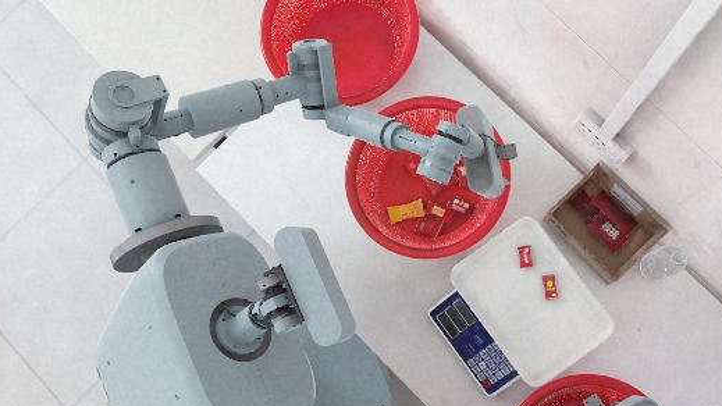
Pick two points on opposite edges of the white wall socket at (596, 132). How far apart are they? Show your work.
Real size: about 12.1 cm
Endpoints: (578, 115), (625, 159)
Apparent size = sqrt((625 - 578)^2 + (159 - 115)^2) = 64 px
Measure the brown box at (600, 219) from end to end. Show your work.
Real size: about 20.2 cm
Endpoints: (570, 189), (639, 258)
Apparent size = sqrt((639 - 570)^2 + (258 - 189)^2) = 98 px
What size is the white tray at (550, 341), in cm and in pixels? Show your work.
Real size: about 30.1 cm
Endpoints: (488, 242), (576, 361)
Apparent size = sqrt((576 - 488)^2 + (361 - 242)^2) = 148 px
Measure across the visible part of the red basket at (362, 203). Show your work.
Real size: about 31.9 cm
Endpoints: (345, 183), (489, 231)
Apparent size = sqrt((489 - 345)^2 + (231 - 183)^2) = 152 px
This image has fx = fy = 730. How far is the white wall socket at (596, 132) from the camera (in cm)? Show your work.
Distance = focal length * real size / apparent size = 730 * 12.1 / 64 = 138.0 cm
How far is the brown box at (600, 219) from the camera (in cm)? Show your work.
Distance = focal length * real size / apparent size = 730 * 20.2 / 98 = 150.5 cm
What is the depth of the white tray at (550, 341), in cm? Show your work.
Distance = focal length * real size / apparent size = 730 * 30.1 / 148 = 148.5 cm
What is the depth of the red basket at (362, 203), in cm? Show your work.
Distance = focal length * real size / apparent size = 730 * 31.9 / 152 = 153.2 cm
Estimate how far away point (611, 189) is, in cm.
157.0
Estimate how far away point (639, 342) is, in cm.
157.1
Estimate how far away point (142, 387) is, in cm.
103.1
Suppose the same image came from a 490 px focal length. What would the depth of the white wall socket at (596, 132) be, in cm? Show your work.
Distance = focal length * real size / apparent size = 490 * 12.1 / 64 = 92.6 cm
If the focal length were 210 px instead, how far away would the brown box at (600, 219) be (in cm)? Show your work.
Distance = focal length * real size / apparent size = 210 * 20.2 / 98 = 43.3 cm
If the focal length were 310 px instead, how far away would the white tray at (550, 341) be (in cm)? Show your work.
Distance = focal length * real size / apparent size = 310 * 30.1 / 148 = 63.0 cm
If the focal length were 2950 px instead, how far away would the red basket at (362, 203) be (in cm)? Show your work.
Distance = focal length * real size / apparent size = 2950 * 31.9 / 152 = 619.1 cm
